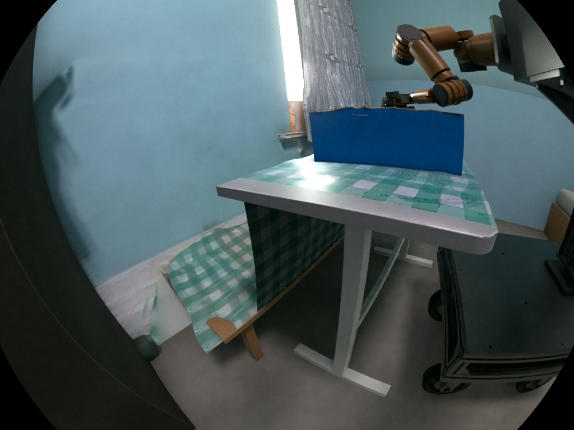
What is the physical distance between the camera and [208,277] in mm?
691

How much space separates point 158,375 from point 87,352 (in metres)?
0.575

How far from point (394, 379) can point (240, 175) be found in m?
1.037

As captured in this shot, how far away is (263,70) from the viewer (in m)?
0.905

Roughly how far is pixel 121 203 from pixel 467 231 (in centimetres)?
82.6

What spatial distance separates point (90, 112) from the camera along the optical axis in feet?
1.367

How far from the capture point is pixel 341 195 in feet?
0.848

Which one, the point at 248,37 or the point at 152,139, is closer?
the point at 152,139

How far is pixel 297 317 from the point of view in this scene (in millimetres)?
882

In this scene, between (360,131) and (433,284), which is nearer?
(360,131)

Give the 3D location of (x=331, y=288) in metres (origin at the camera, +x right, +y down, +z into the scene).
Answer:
(0.220, 0.366, 1.030)

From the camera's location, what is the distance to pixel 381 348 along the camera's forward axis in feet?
2.188

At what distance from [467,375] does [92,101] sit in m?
1.212

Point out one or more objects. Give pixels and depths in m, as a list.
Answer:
- cardboard box [360,137]: 0.391 m

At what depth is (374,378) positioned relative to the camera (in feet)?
1.827

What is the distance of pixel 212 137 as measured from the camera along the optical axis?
79.7 cm

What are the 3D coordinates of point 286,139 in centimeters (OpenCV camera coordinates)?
(-0.2, -41.3, 114.1)

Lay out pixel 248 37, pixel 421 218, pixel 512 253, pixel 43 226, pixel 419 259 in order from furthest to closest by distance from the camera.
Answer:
pixel 419 259 > pixel 248 37 > pixel 512 253 > pixel 43 226 > pixel 421 218
